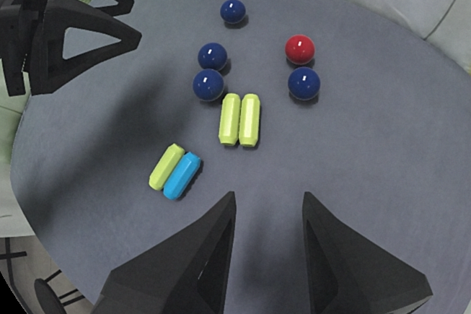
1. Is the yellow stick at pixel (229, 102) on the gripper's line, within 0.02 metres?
No.
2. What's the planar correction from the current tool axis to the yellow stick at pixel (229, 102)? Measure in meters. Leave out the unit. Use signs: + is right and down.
[-0.040, -0.021]
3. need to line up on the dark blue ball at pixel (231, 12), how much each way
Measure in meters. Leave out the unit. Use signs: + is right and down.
[-0.049, -0.118]
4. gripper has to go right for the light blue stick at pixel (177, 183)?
No.
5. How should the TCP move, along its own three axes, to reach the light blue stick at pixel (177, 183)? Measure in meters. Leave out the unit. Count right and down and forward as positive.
[-0.088, 0.043, 0.059]
